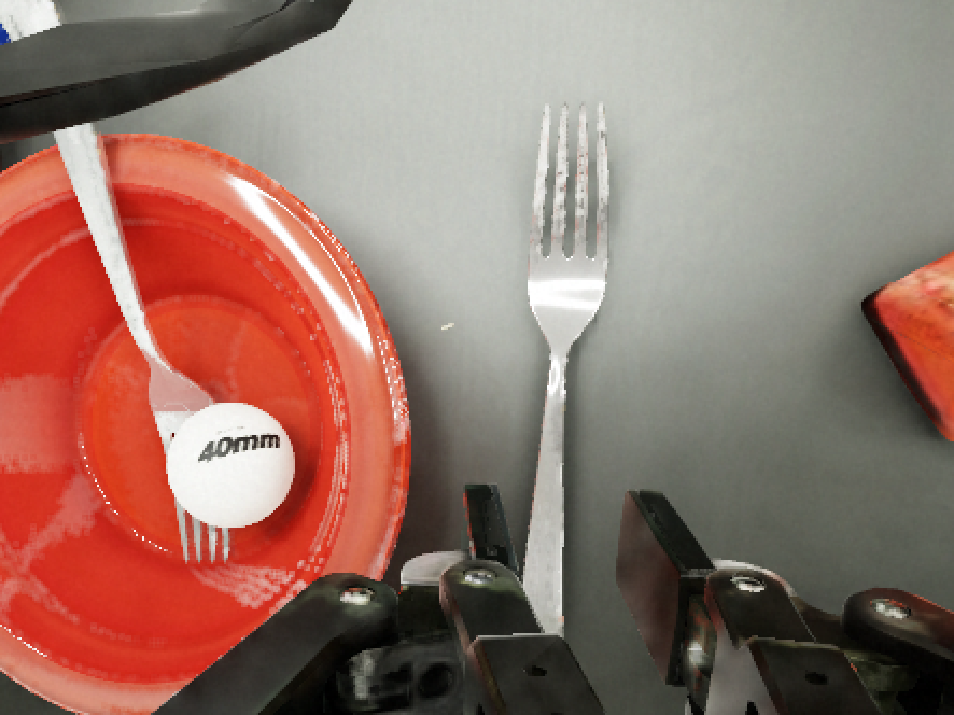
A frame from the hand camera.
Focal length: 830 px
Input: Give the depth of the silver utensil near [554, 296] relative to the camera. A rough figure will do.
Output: Approximately 26 centimeters
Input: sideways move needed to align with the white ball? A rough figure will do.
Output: Left: 9 centimeters
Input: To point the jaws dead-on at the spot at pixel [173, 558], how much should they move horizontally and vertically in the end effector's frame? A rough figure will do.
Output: Left: 12 centimeters, then down: 6 centimeters
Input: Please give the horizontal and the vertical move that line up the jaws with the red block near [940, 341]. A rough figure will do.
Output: Right: 10 centimeters, then up: 3 centimeters
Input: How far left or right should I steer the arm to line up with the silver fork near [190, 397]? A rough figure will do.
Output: Left: 10 centimeters
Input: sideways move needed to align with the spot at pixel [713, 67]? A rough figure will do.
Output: Right: 6 centimeters
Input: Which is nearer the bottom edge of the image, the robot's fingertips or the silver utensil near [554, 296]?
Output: The robot's fingertips
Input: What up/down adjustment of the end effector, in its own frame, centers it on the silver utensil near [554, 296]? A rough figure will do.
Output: Up: 3 centimeters
